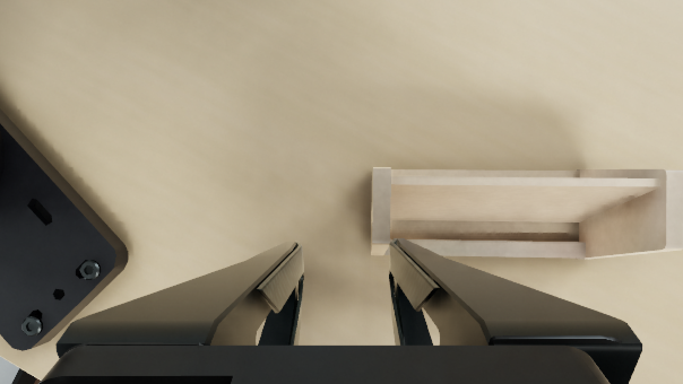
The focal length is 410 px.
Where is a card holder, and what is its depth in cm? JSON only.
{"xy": [547, 206], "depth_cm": 16.7}
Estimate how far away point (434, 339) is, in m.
0.20
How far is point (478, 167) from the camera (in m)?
0.20
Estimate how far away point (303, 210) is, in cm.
20.4
